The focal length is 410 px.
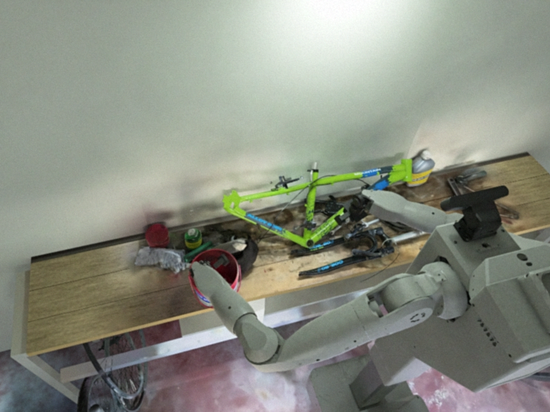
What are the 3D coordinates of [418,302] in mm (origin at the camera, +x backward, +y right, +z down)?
(-1088, 368, 251)

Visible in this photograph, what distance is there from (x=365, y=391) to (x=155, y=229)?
1278 millimetres

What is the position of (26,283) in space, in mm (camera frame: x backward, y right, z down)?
(-1750, -1123, 352)

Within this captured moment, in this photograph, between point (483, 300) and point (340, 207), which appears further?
point (340, 207)

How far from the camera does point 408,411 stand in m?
2.005

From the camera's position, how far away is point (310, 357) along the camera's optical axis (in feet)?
3.685

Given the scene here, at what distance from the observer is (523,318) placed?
938mm

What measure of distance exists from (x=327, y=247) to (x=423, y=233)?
0.460 meters

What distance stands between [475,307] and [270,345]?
0.530m

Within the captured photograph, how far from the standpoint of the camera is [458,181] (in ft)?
7.350

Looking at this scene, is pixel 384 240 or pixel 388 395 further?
pixel 388 395

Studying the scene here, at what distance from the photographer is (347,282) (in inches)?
86.08

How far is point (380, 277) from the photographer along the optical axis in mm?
2221

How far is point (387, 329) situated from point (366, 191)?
0.707 m

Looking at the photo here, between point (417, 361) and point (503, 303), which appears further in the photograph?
point (417, 361)

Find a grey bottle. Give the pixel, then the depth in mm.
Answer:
(421, 176), 2169 mm

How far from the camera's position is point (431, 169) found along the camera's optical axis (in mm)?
2154

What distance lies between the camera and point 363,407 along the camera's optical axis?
217.9 centimetres

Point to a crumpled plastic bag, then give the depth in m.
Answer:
(158,255), 1.800 m
